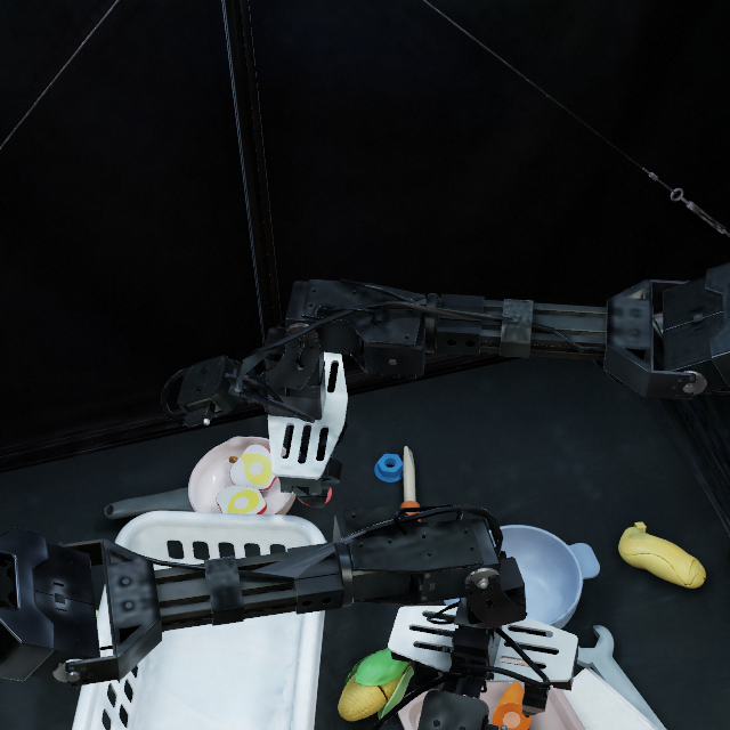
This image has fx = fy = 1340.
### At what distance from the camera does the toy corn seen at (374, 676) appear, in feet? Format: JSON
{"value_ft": 4.0}

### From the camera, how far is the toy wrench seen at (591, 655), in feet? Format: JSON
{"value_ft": 4.2}

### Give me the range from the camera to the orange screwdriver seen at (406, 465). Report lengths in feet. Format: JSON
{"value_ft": 4.7}

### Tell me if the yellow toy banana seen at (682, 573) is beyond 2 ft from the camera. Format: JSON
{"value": true}

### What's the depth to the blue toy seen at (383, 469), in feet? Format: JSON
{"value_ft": 4.7}

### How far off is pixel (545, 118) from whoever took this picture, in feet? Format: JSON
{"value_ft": 4.3}

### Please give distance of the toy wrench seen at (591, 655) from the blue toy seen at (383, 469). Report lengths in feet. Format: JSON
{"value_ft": 1.0}

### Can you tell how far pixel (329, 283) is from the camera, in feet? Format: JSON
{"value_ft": 3.5}

